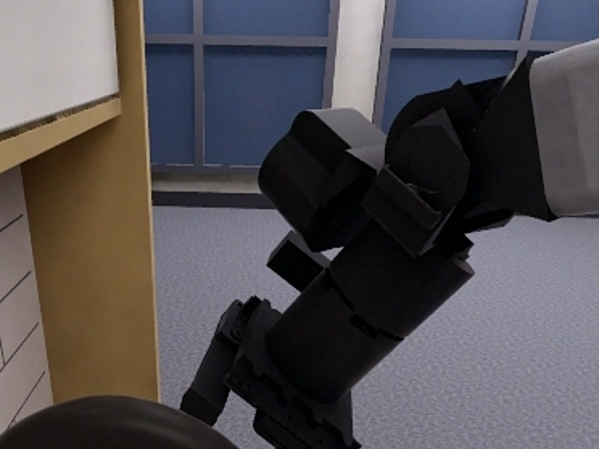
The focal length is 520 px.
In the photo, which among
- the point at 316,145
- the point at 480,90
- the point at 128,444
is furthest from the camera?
the point at 316,145

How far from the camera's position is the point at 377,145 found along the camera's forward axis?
10.95 inches

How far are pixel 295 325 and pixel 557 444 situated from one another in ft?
4.70

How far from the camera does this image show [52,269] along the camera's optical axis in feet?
1.03

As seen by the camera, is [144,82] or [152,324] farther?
[152,324]

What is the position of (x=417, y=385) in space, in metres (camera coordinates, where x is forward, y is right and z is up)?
(1.624, 0.357, -0.499)

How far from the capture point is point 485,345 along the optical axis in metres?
1.89

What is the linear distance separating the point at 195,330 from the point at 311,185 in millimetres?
1638

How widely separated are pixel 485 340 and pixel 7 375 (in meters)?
1.87

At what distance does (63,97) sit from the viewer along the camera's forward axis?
19.7 centimetres

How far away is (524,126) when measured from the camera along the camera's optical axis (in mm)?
192

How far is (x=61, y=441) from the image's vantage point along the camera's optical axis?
0.583 ft

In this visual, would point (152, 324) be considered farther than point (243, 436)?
No

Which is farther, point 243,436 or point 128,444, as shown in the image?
point 243,436

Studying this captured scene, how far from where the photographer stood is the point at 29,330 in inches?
12.03

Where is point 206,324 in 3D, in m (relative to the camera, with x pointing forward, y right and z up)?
(1.873, -0.347, -0.371)

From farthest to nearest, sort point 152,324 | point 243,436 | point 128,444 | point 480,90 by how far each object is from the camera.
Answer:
1. point 243,436
2. point 152,324
3. point 480,90
4. point 128,444

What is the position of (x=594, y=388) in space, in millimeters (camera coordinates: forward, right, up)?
(1692, 898, -511)

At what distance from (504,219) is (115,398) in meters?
0.20

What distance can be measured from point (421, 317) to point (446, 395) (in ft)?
4.77

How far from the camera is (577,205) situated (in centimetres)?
18.7

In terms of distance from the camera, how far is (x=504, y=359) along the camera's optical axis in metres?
1.81

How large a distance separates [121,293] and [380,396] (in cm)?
136.2
